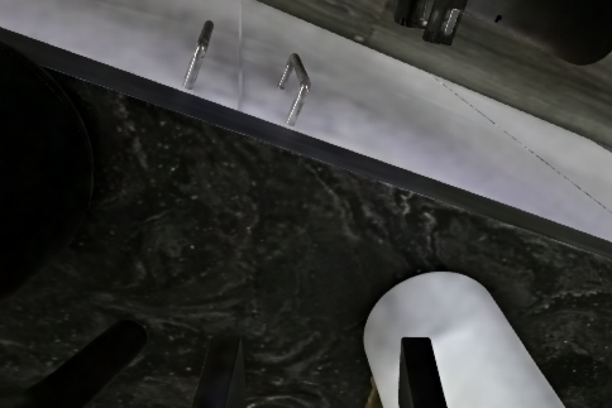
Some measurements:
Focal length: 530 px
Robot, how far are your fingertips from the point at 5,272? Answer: About 15.9 centimeters
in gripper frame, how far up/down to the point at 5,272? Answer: Down by 2.8 centimeters
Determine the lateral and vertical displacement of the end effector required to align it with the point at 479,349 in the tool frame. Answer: Right by 8.4 centimeters / down by 10.3 centimeters
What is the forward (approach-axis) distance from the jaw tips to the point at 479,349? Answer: About 12.1 centimeters
